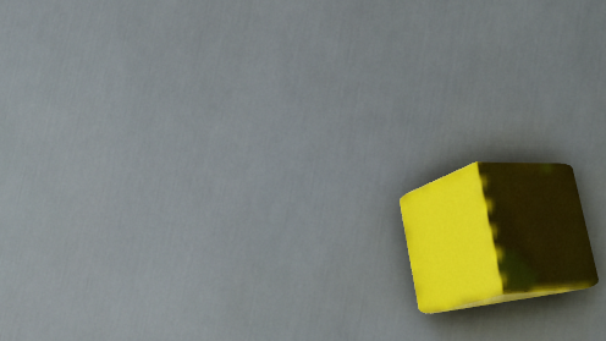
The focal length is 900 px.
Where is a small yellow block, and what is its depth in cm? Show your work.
Pixel: (461, 264)
Edge pixels: (408, 245), (583, 216)
Apparent span = √((583 - 408)² + (245 - 216)²) = 177 px
Actual span ≈ 3.9 cm
Depth = focal length · actual span / apparent span = 900 · 3.9 / 177 = 19.8 cm
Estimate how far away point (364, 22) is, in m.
0.228
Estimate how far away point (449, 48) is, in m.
0.220
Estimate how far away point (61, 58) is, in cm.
25.3
